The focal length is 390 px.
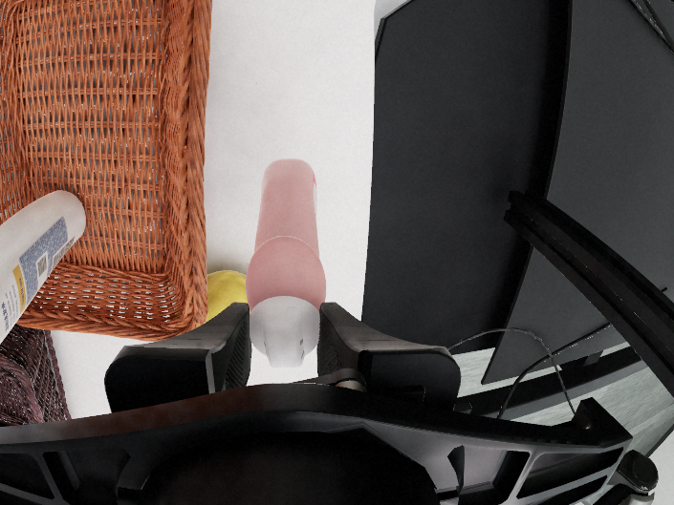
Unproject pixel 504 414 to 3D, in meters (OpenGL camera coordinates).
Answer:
(0.245, -0.230, -0.492)

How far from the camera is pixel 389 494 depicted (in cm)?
4.5

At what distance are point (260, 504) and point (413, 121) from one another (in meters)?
0.318

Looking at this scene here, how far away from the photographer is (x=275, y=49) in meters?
0.251

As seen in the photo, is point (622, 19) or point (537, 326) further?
point (537, 326)

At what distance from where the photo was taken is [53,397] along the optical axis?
1.131 feet

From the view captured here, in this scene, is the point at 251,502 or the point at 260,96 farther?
the point at 260,96

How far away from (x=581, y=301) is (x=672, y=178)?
0.207 meters

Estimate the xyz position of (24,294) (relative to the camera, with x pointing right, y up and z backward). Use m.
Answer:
(-0.190, -0.028, -0.183)

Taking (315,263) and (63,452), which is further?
(315,263)

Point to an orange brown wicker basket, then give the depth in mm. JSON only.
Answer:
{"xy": [179, 25], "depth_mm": 188}

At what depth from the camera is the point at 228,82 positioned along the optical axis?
0.841 feet

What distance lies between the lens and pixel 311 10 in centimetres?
24.1

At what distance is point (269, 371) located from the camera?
0.415 meters

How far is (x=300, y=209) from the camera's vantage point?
0.551 feet

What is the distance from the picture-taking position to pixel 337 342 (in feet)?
0.357

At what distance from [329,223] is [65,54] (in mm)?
259

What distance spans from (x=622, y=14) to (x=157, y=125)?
1.424 ft
